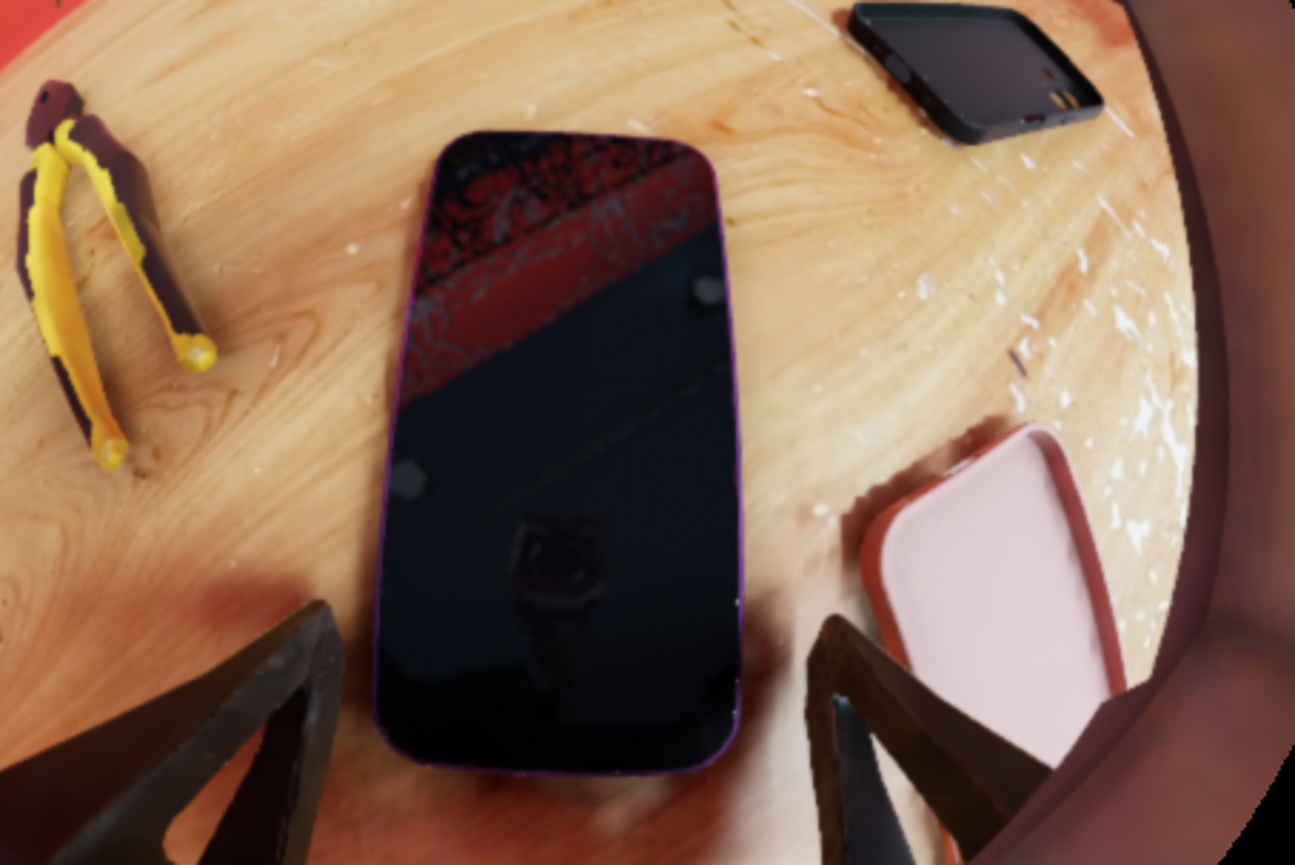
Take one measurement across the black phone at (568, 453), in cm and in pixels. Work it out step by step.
Actual size: about 7.1 cm
Edge pixels: (388, 448), (741, 459)
Size in the image = sqrt((741 - 388)^2 + (459 - 448)^2) = 353 px
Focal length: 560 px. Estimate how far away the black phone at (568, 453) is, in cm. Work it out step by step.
Distance = focal length * actual size / size in the image = 560 * 7.1 / 353 = 11.3 cm
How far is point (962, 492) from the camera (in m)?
0.114
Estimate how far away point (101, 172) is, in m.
0.118
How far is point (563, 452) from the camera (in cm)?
10.7
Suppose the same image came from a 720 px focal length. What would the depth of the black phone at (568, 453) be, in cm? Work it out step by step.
Distance = focal length * actual size / size in the image = 720 * 7.1 / 353 = 14.5 cm
